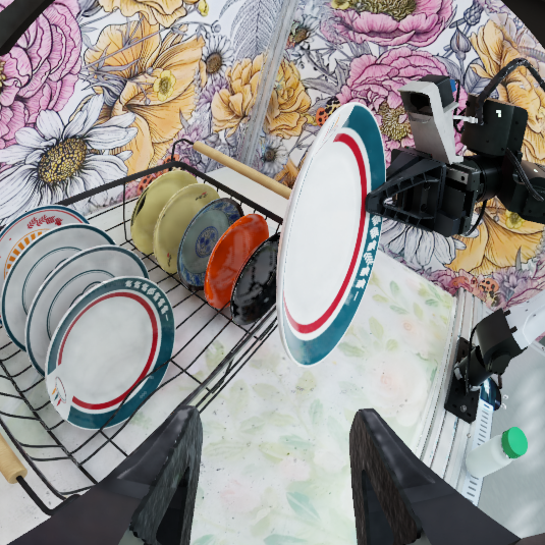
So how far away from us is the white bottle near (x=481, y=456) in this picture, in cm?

36.9 cm

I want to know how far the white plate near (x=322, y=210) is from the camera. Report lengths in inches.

7.9 in

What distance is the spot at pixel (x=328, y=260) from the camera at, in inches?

9.1 in

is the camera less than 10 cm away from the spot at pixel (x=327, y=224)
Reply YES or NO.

NO

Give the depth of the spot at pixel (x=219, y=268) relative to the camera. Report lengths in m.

0.466 m

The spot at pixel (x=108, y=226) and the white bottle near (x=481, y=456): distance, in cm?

75.1 cm

